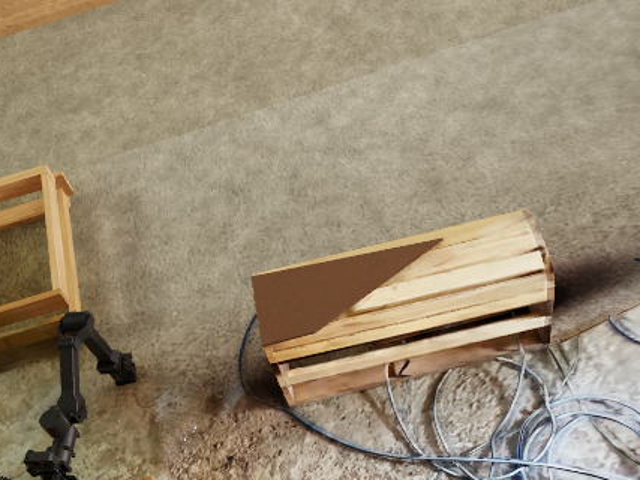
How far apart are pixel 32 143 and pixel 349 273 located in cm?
177.7

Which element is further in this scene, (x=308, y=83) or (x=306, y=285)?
(x=308, y=83)

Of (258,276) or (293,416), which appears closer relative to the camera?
(258,276)

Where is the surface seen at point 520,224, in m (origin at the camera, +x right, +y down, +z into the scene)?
(0.546, -0.043, 2.327)

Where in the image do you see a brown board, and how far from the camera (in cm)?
(282, 312), 227.4 cm

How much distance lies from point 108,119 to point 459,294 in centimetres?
185.0

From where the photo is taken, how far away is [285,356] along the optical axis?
232.5cm

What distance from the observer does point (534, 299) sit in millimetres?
2311

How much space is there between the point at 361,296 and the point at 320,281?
0.125 m

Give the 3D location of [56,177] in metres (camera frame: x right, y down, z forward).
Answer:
(-0.959, -0.226, 3.156)

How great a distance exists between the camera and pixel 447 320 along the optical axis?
232.0 centimetres

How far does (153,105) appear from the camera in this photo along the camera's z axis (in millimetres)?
3505

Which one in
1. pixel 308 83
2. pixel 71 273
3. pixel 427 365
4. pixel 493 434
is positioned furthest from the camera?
pixel 308 83

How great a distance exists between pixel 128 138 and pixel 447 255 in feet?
5.311

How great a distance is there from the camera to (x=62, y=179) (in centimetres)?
316.9

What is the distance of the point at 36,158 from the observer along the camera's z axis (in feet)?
11.258

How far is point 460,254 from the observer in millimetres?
2300

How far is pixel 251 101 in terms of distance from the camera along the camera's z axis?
3422 mm
